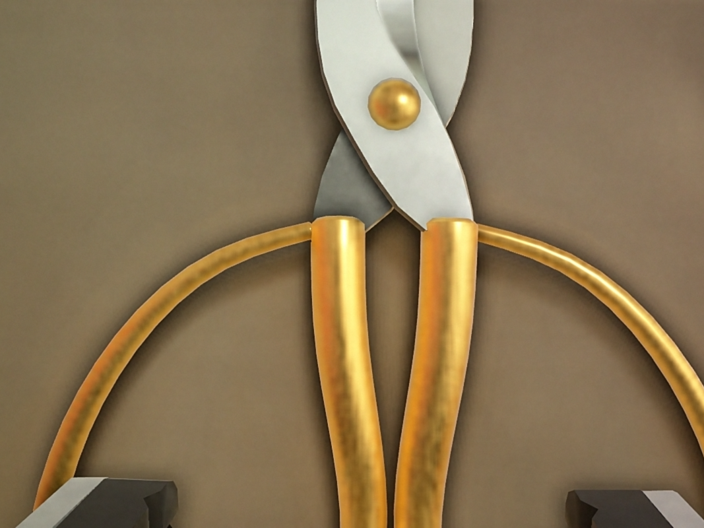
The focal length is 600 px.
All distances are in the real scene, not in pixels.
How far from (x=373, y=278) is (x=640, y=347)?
0.05 meters

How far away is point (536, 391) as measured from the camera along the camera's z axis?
10.4cm

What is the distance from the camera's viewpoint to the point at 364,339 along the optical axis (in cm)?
9.9

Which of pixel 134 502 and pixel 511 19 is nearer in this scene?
pixel 134 502

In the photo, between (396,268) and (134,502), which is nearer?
(134,502)

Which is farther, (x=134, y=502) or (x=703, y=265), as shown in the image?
(x=703, y=265)

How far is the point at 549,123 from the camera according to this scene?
0.352ft

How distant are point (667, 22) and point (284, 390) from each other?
96 millimetres

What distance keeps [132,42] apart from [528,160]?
0.253ft

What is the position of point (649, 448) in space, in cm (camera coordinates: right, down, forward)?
(5.1, 3.2, 10.2)

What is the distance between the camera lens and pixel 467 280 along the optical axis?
97 mm

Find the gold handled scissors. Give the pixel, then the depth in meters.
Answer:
[375,167], 0.099 meters

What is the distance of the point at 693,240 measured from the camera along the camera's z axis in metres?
0.10

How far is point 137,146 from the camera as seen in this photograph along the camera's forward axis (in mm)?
113

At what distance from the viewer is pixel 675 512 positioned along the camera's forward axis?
7.7 centimetres

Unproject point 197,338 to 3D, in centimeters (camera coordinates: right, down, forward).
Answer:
(-2.8, 1.4, 10.9)

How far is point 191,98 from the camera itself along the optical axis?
113 mm
